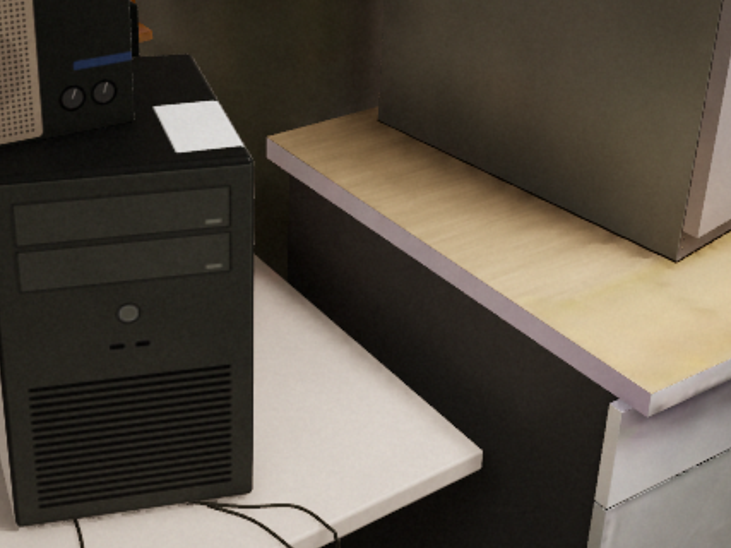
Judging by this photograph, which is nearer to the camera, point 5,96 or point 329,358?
point 5,96

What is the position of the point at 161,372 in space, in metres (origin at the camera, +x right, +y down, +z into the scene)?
(-0.187, 0.091, 1.428)

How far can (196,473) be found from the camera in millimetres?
1501

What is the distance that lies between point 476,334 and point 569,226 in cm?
17.0

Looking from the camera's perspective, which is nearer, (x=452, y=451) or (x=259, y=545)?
(x=259, y=545)

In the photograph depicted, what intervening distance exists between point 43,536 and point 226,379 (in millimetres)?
233

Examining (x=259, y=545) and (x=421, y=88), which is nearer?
(x=259, y=545)

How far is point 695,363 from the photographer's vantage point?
149.3cm

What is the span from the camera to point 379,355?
183.4 centimetres

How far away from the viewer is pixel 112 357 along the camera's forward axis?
1.405 meters

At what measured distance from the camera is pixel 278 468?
157.7 cm

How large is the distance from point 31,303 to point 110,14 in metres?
0.259

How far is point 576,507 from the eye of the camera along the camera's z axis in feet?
5.228

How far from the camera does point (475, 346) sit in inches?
65.50

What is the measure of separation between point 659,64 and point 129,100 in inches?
21.81

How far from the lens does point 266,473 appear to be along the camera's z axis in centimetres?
156.9

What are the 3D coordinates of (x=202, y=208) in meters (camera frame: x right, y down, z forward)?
(-0.141, -0.057, 1.350)

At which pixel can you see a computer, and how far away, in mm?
(101,387), 1419 mm
